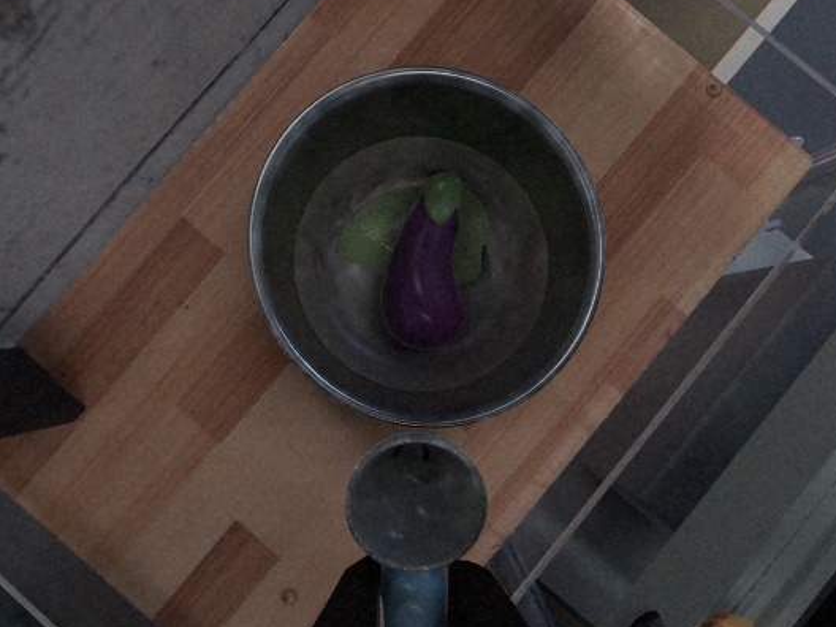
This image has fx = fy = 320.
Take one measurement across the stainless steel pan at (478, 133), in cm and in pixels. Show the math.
Physical span ≈ 12.2 cm
Edge pixels: (296, 115), (555, 374)
Apparent span = √((555 - 296)² + (374 - 115)²) = 366 px
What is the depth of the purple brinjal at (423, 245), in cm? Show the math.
Physical span ≈ 7.3 cm
Edge pixels: (422, 349), (424, 182)
Apparent span = √((424 - 422)² + (349 - 182)²) = 167 px
Depth = focal length × physical span / apparent span = 320 × 7.3 / 167 = 14.0 cm
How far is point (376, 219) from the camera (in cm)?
15.4
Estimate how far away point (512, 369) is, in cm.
12.3
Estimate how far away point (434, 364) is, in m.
0.150
